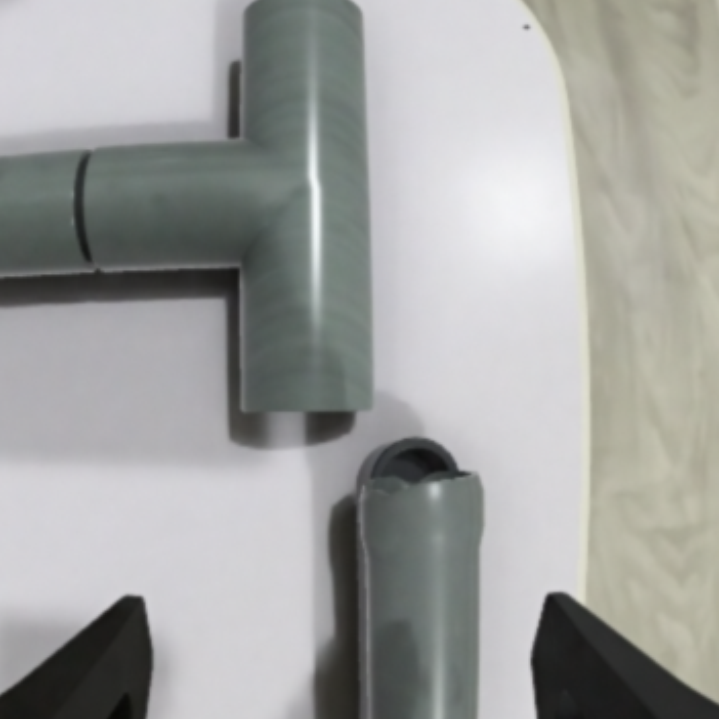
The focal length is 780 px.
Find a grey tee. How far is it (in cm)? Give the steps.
Position in the image: (318, 158)
Edges: (76, 205), (370, 198)
Size in pixels = √((370 − 76)² + (205 − 198)²) = 294 px
Physical size ≈ 6.8 cm
Distance from the camera = focal length × physical size ÷ size in pixels = 780 × 6.8 ÷ 294 = 18.0 cm
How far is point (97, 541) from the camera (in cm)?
20.2
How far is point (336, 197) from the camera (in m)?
0.171
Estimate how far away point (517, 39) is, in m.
0.201
